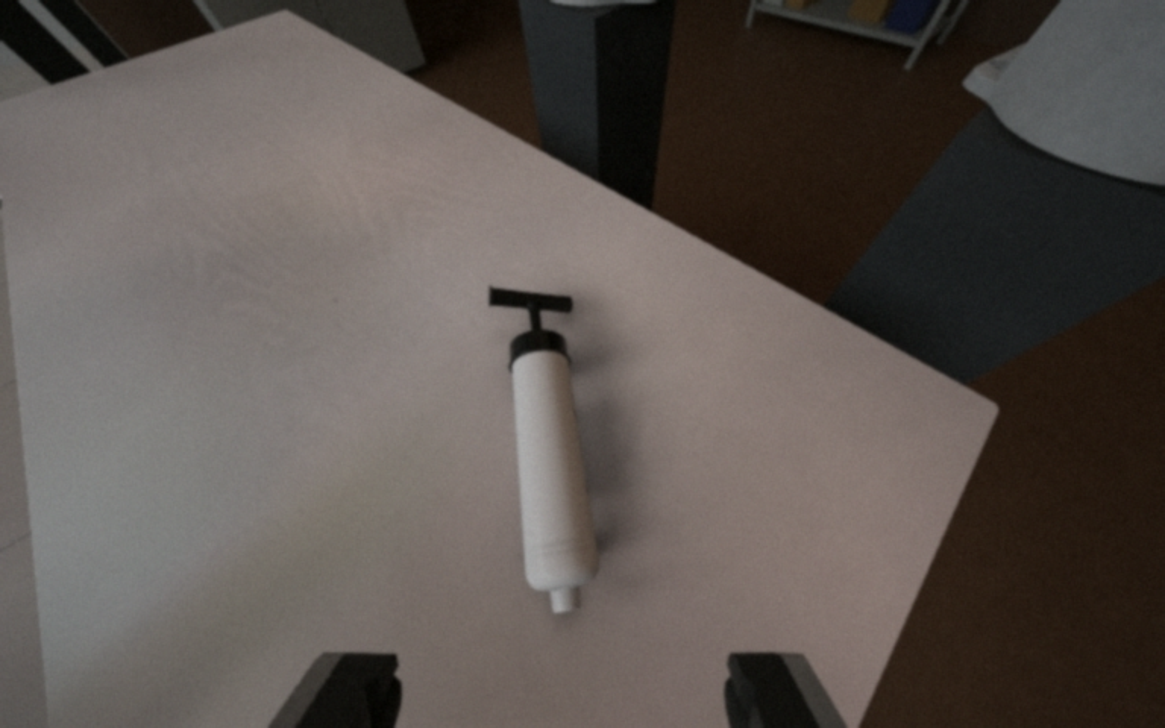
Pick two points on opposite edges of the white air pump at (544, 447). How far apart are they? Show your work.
Physical span ≈ 18.2 cm
Opposite edges: (529, 293), (561, 612)
Apparent span = √((561 − 529)² + (612 − 293)²) = 321 px
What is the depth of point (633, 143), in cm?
55.6
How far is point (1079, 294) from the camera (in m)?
0.25
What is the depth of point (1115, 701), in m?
0.68
